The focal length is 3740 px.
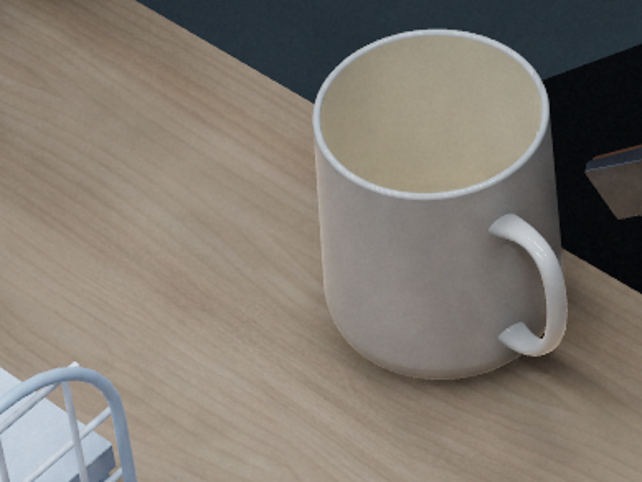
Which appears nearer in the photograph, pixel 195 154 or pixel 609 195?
pixel 609 195

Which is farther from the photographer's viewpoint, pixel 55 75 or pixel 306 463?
pixel 55 75

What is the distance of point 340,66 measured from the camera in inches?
48.90

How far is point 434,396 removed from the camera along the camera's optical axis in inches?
49.78

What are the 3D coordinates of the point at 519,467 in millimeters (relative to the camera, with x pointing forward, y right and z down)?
(1241, 66, 75)

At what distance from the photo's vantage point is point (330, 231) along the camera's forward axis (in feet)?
4.07

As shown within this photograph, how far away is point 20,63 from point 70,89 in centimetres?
2.4

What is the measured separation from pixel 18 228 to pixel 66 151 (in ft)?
0.13

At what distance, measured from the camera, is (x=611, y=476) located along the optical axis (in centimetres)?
123.5

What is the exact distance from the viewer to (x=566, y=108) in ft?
5.51

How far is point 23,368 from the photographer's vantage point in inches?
50.67

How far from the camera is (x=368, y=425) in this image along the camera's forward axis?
125.8cm

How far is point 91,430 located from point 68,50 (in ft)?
1.42

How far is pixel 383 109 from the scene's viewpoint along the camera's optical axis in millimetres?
1271

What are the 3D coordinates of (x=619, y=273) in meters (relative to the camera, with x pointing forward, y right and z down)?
(1.611, 0.129, 0.014)

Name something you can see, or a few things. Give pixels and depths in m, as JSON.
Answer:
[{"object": "cream mug", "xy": [410, 114], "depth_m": 1.278}]

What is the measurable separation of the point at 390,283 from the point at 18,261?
0.16 meters

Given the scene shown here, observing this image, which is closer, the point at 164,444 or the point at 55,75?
the point at 164,444
